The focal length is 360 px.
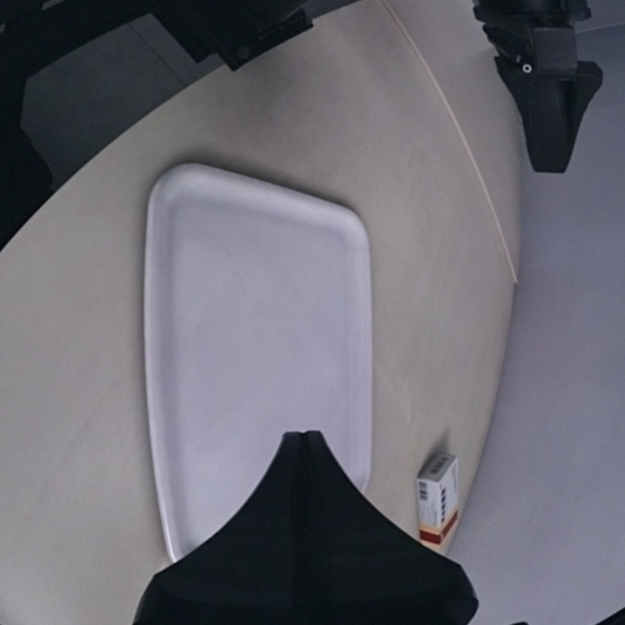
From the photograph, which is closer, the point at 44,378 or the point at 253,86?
the point at 44,378

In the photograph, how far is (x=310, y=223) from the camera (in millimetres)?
273

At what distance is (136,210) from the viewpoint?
17.8 cm

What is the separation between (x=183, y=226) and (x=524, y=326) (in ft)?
2.46

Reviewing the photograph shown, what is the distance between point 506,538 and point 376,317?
0.47 meters

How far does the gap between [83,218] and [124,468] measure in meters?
0.14

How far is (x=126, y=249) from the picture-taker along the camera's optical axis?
0.17 metres

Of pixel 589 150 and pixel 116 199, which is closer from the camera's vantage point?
pixel 116 199

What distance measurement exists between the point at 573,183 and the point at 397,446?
1.01 meters

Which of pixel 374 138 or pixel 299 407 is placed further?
pixel 374 138

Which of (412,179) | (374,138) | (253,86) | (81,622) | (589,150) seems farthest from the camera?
(589,150)

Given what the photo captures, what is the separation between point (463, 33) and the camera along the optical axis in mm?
768

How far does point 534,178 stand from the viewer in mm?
970

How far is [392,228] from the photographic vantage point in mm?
366

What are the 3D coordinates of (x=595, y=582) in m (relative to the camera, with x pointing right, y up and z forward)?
(0.432, -0.408, 0.311)

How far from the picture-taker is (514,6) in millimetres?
120

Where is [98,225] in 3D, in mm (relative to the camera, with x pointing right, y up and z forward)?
(-113, 46, 162)

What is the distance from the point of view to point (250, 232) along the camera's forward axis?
23.2 centimetres

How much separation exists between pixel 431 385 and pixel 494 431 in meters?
0.30

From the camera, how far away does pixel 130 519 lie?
0.539 ft

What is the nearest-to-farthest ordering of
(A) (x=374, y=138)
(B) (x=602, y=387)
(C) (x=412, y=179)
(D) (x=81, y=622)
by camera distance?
(D) (x=81, y=622)
(A) (x=374, y=138)
(C) (x=412, y=179)
(B) (x=602, y=387)

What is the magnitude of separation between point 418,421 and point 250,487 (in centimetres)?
24.1

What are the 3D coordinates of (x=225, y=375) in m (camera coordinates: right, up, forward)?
(-0.053, -0.039, 0.215)
